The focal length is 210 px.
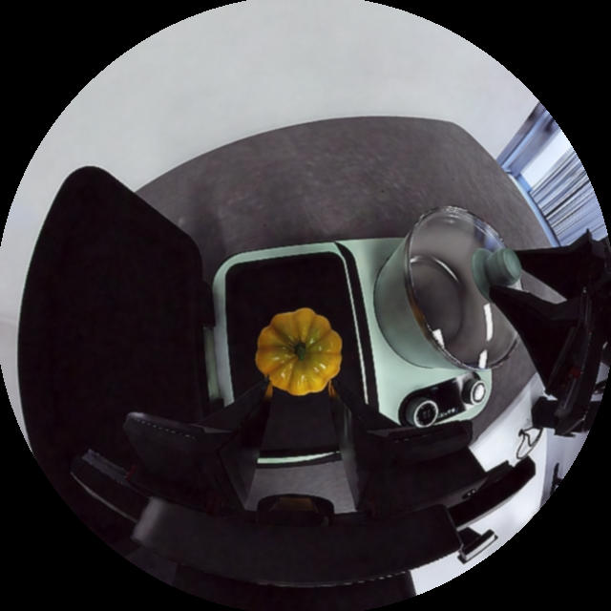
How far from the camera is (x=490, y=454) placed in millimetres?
221

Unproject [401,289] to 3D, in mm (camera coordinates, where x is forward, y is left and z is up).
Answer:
(161, -78, 13)

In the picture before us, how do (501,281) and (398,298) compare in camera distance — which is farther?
(398,298)

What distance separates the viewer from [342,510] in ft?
0.715

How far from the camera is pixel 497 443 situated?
22.5 cm

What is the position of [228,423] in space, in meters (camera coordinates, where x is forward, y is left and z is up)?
(0.068, 0.029, -0.044)

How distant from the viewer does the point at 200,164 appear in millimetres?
364

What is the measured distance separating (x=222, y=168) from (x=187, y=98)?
18.3cm

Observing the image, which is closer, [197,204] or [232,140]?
[197,204]

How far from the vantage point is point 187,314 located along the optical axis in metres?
0.185

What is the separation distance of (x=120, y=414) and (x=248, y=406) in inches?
3.97

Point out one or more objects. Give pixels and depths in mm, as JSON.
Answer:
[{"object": "clear lid", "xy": [470, 334], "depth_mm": 127}, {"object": "yellow pumpkin", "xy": [305, 368], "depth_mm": 174}, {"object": "green small pot", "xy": [411, 345], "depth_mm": 174}]

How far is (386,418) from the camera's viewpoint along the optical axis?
2.82 inches

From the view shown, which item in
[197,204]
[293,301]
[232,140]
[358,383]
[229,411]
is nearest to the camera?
[229,411]

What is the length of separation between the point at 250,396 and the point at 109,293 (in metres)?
0.118

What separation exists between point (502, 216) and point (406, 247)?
1.603 feet

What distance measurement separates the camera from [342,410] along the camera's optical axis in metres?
0.089

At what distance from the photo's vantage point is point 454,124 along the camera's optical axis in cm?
44.5
